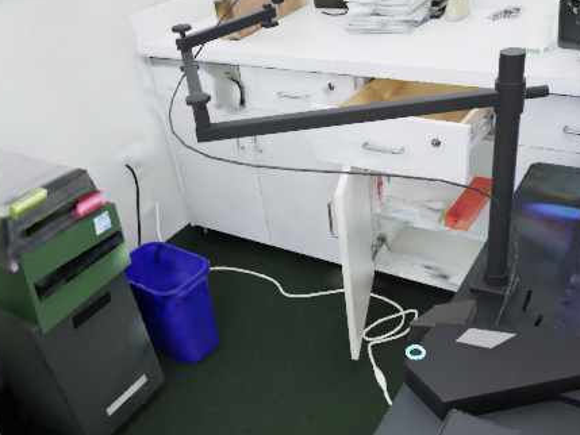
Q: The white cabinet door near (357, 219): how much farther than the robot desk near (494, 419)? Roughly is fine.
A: 0.9 m
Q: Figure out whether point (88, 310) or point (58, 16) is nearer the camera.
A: Point (88, 310)
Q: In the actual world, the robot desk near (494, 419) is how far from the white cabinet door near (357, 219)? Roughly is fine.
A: 1.0 m
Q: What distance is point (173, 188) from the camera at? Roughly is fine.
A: 2.4 m
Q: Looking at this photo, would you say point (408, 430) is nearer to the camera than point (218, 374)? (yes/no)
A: Yes
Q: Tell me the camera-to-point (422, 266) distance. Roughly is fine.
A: 2.1 m
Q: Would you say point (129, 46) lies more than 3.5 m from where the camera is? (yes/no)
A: No
